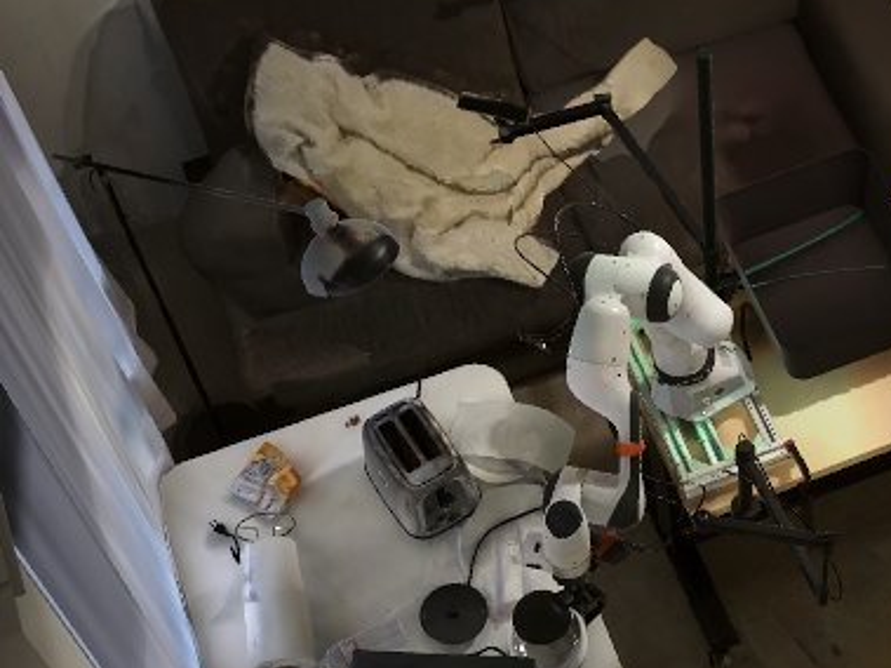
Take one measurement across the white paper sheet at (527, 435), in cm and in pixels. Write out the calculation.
Physical size: about 26.5 cm
Opposite edges: (454, 420), (573, 445)
Size in the image = sqrt((573 - 454)^2 + (445 - 420)^2) = 122 px
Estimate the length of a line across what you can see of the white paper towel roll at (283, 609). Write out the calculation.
Physical size: about 12.9 cm
Opposite edges: (244, 615), (307, 606)
Size in the image = sqrt((307 - 244)^2 + (615 - 606)^2) = 64 px
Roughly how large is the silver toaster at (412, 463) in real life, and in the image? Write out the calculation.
Physical size: about 28.6 cm
Opposite edges: (381, 410), (451, 527)
Size in the image = sqrt((451 - 381)^2 + (527 - 410)^2) = 136 px
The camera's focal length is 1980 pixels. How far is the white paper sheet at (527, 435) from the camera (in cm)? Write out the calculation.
Depth = focal length * physical size / size in the image = 1980 * 26.5 / 122 = 430.1 cm
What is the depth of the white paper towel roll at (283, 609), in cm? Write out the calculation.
Depth = focal length * physical size / size in the image = 1980 * 12.9 / 64 = 399.1 cm
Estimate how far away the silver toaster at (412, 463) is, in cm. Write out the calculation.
Depth = focal length * physical size / size in the image = 1980 * 28.6 / 136 = 416.4 cm
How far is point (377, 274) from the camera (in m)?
3.84
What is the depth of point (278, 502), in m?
4.22
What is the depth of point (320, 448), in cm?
430.7
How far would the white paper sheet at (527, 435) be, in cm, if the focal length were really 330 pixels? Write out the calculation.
Depth = focal length * physical size / size in the image = 330 * 26.5 / 122 = 71.7 cm
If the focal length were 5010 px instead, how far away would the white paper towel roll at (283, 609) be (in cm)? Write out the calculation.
Depth = focal length * physical size / size in the image = 5010 * 12.9 / 64 = 1009.8 cm
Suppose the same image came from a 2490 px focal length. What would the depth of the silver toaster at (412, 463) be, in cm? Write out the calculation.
Depth = focal length * physical size / size in the image = 2490 * 28.6 / 136 = 523.6 cm
